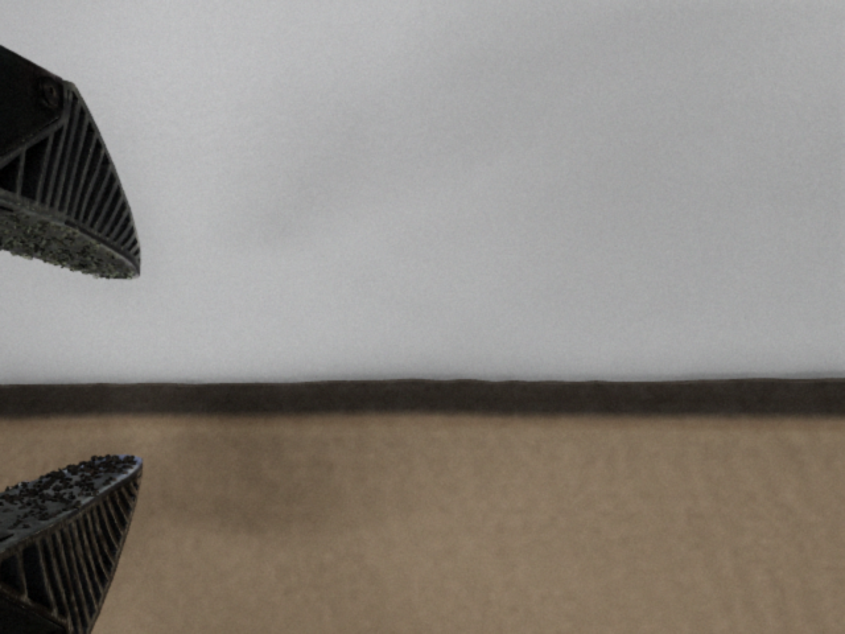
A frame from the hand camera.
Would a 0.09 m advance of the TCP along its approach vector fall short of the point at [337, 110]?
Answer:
no
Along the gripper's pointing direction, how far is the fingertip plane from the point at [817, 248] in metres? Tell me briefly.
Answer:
0.028 m.
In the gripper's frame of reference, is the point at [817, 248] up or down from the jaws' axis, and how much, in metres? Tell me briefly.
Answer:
It's 0.029 m up in the gripper's frame.
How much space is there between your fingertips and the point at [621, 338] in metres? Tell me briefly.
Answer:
approx 0.120 m
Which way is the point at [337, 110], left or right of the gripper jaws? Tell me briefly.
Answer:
Right.
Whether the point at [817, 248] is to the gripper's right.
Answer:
yes
